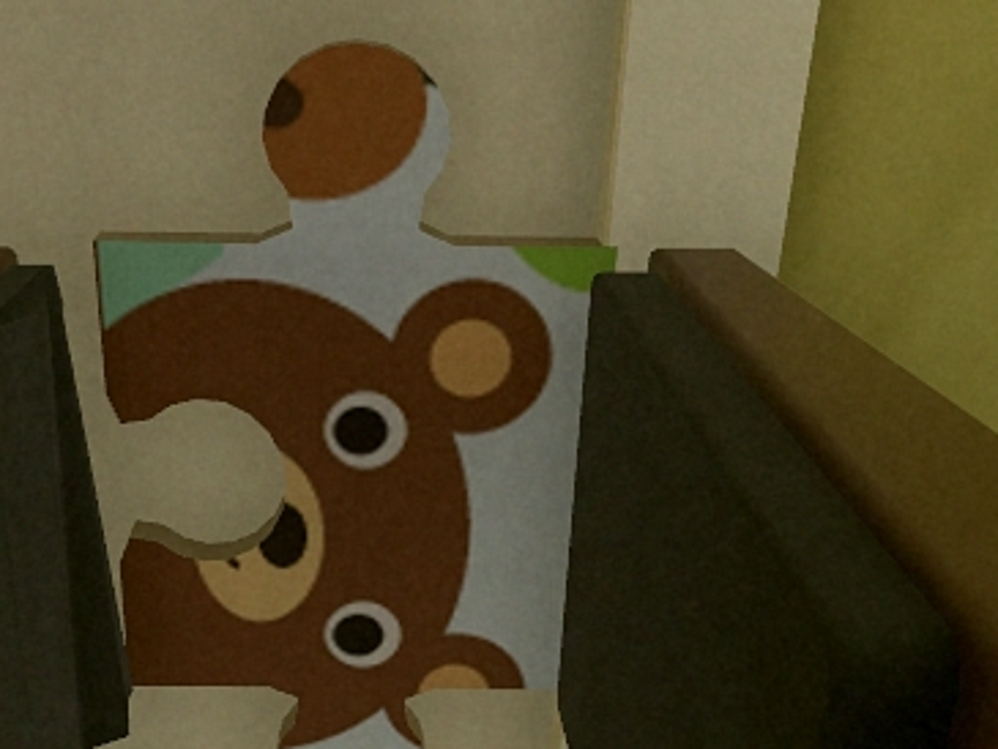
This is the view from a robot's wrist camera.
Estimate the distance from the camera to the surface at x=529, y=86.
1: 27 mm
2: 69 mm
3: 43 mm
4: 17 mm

2

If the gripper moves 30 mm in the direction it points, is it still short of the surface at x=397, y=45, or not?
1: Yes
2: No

2

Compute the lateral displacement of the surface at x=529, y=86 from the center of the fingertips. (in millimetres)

Right: 11 mm.

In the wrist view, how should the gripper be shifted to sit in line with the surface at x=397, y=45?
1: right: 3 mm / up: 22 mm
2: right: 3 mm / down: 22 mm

1

